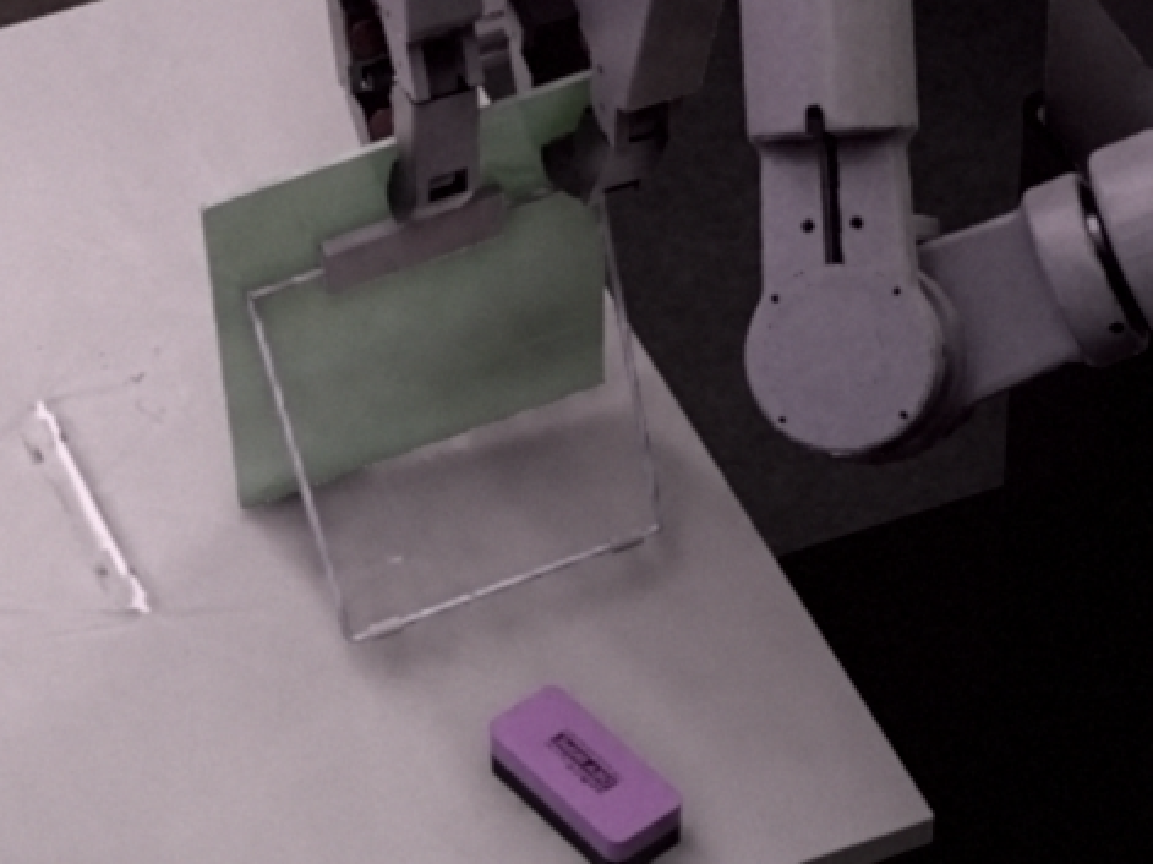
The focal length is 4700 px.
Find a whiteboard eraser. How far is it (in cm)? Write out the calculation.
Pixel: (552, 772)
Endpoints: (506, 710), (663, 854)
Apparent span = sqrt((663 - 506)**2 + (854 - 710)**2) = 213 px
Physical span ~ 11.2 cm
Depth = focal length * physical span / apparent span = 4700 * 11.2 / 213 = 247.1 cm
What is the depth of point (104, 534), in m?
2.596
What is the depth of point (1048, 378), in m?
2.643
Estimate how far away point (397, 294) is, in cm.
248.1
